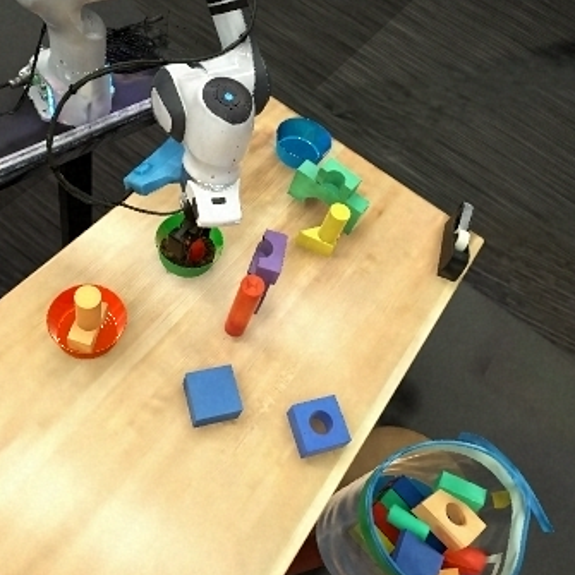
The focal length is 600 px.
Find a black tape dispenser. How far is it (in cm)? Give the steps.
Position in the image: (459, 251)
Endpoints: (450, 281), (463, 202)
Apparent span = √((463 - 450)² + (281 - 202)²) = 80 px
Physical span ≈ 16.8 cm
Depth = focal length × physical span / apparent span = 600 × 16.8 / 80 = 126.0 cm
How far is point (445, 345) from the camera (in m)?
2.292
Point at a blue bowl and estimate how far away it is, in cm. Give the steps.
Position in the image: (304, 141)
Endpoints: (276, 143), (330, 143)
Apparent span = 330 - 276 = 54 px
Physical span ≈ 11.7 cm
Depth = focal length × physical span / apparent span = 600 × 11.7 / 54 = 130.0 cm
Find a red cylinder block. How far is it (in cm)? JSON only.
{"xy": [246, 289], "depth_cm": 89.9}
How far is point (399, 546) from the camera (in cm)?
101.9
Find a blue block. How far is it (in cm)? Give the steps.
Position in the image: (206, 392)
Endpoints: (206, 369), (218, 422)
Apparent span = √((218 - 206)² + (422 - 369)²) = 54 px
Physical span ≈ 8.2 cm
Depth = focal length × physical span / apparent span = 600 × 8.2 / 54 = 91.1 cm
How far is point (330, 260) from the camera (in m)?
1.157
